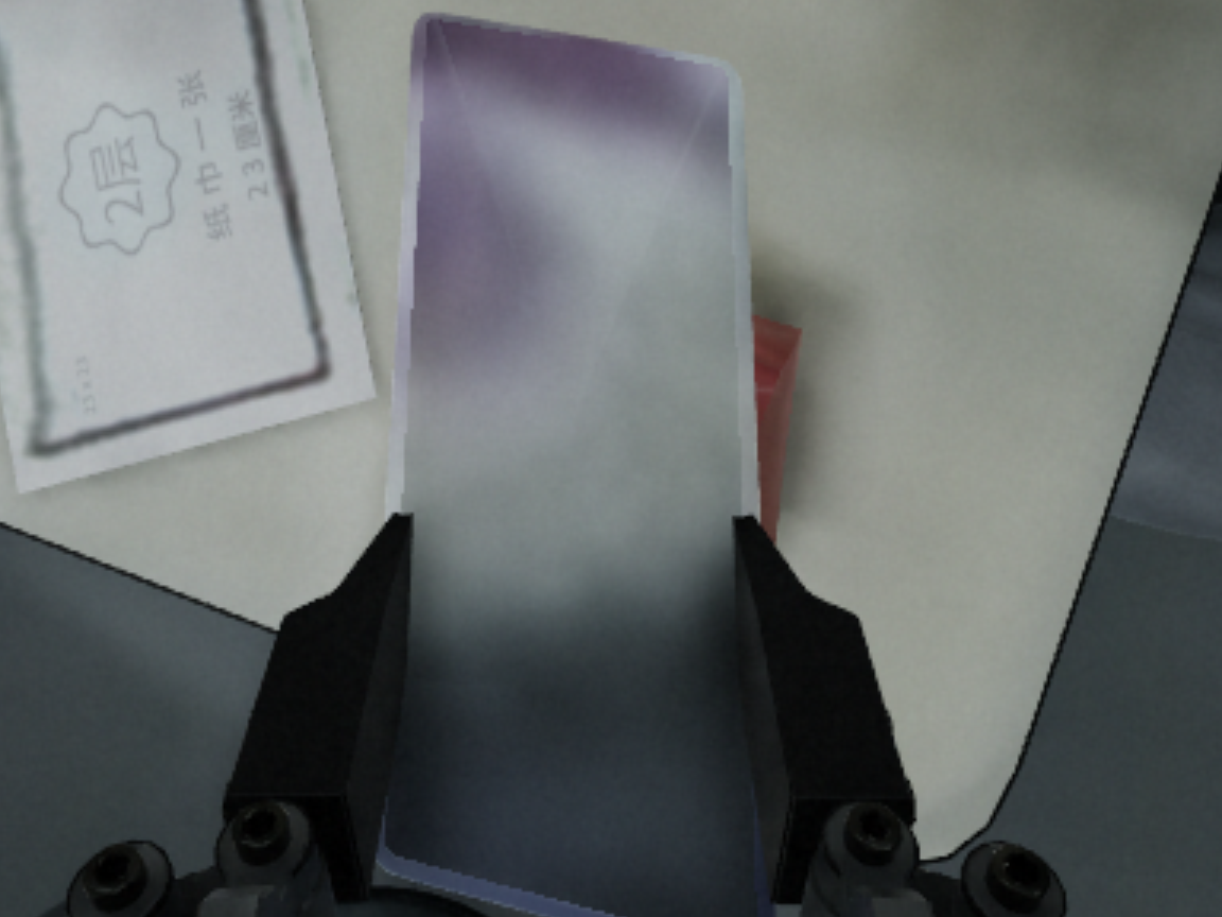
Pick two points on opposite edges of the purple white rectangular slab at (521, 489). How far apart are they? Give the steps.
True span ≈ 5.5 cm
Edge pixels: (388, 486), (760, 496)
Span in pixels = √((760 − 388)² + (496 − 486)²) = 372 px
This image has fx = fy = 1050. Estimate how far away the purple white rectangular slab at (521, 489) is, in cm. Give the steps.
Distance = focal length × true span / span in pixels = 1050 × 5.5 / 372 = 15.5 cm
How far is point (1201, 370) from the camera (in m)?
0.80
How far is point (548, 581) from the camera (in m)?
0.15
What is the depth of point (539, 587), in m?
0.15
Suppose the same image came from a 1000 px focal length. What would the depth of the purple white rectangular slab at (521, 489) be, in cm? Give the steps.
Distance = focal length × true span / span in pixels = 1000 × 5.5 / 372 = 14.8 cm
